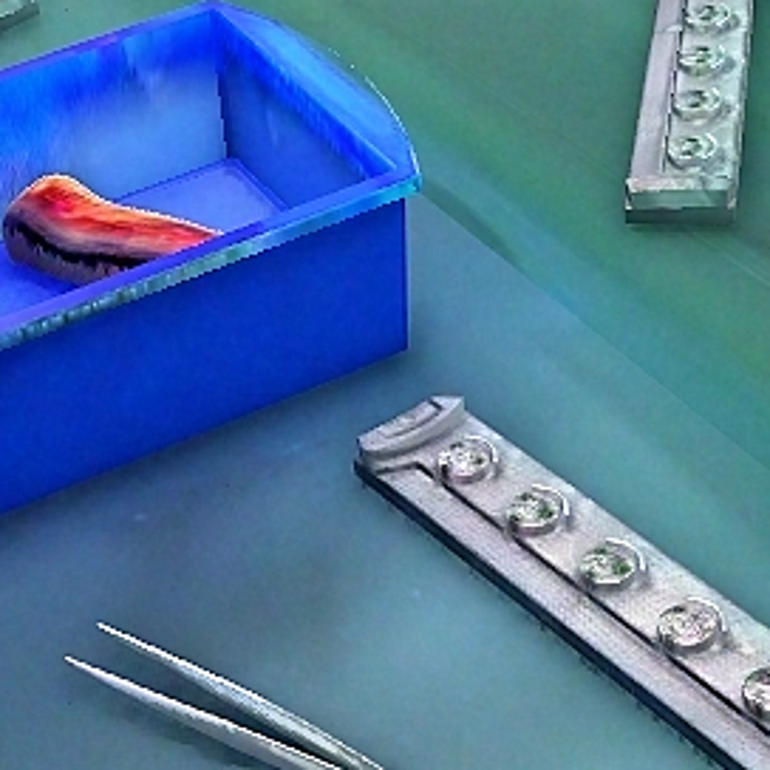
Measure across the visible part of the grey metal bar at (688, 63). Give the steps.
Real span ≈ 4.0 cm
Edges: (648, 60), (746, 68)
Apparent span = √((746 − 648)² + (68 − 60)²) = 98 px
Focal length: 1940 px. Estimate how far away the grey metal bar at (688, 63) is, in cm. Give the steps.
Depth = focal length × real span ÷ apparent span = 1940 × 4.0 ÷ 98 = 79.2 cm
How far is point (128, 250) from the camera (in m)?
0.666
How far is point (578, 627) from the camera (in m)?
0.541
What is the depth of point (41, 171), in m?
0.705
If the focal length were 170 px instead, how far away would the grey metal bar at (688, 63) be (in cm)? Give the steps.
Depth = focal length × real span ÷ apparent span = 170 × 4.0 ÷ 98 = 6.9 cm
